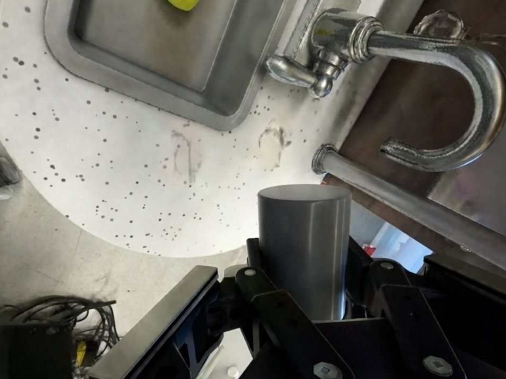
- Compute the depth of the tap spout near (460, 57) in camera coordinates.
- About 8.2 in from the camera.
- In this wrist-cam shot, is the tap lever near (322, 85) right of the fingers? Yes or no?
- yes
- By how much, and which way, is the tap spout off to the side of the gripper?
- It comes to 4.7 in right.
